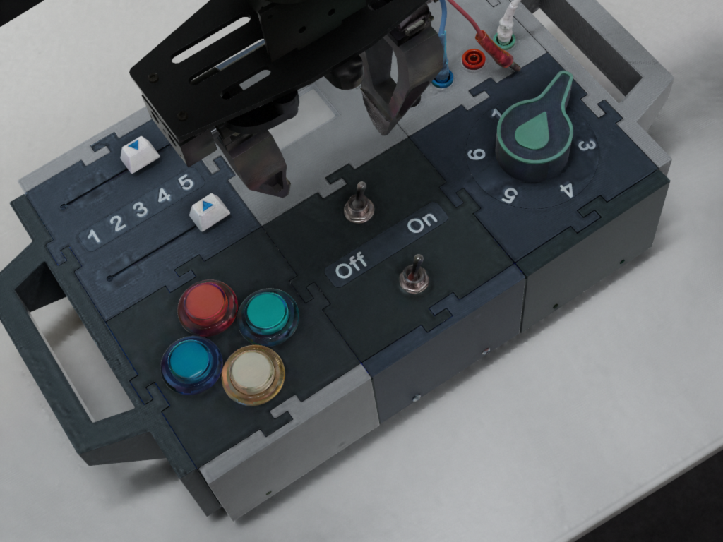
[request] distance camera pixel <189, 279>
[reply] I'd estimate 64.7 centimetres.
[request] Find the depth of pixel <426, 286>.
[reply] Approximately 63.3 centimetres.
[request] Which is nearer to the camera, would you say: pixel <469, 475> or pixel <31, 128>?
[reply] Pixel <469, 475>.
